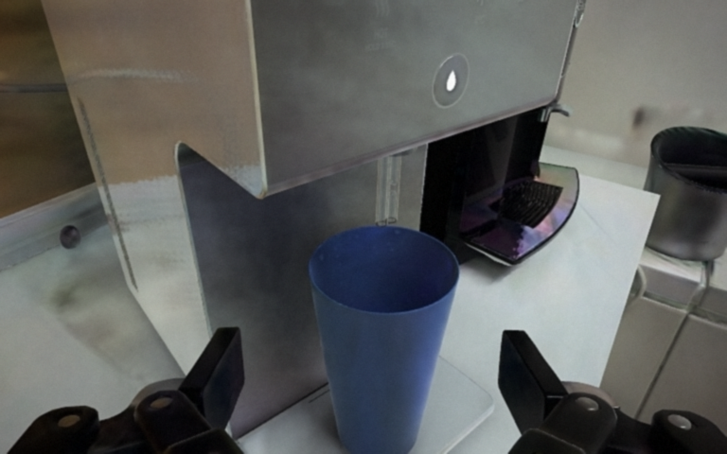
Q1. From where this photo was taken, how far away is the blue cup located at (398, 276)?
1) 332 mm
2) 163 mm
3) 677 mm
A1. 1) 332 mm

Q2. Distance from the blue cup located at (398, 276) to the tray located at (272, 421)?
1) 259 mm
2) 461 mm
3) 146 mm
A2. 3) 146 mm

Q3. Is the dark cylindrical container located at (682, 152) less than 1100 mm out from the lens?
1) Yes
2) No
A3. 1) Yes

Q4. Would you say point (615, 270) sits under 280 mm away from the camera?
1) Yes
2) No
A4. 2) No

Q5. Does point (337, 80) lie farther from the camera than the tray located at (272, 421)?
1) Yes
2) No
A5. 2) No

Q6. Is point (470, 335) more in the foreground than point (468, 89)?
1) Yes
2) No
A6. 2) No

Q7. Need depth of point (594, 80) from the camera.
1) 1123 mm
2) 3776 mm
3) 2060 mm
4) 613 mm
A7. 1) 1123 mm

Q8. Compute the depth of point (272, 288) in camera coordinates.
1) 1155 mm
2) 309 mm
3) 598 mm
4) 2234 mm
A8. 2) 309 mm

